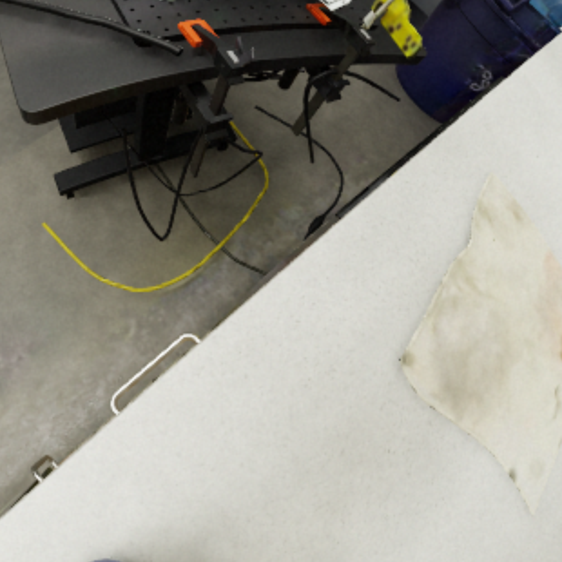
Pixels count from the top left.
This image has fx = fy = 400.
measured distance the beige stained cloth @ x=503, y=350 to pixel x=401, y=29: 0.44 m.
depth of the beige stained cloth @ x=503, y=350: 0.38 m.
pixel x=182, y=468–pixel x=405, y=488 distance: 0.19 m.
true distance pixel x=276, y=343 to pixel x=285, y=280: 0.05 m.
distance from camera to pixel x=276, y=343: 0.29 m.
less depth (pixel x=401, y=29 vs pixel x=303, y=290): Pixel x=303, y=290.
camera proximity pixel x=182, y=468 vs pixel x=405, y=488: Pixel x=182, y=468.
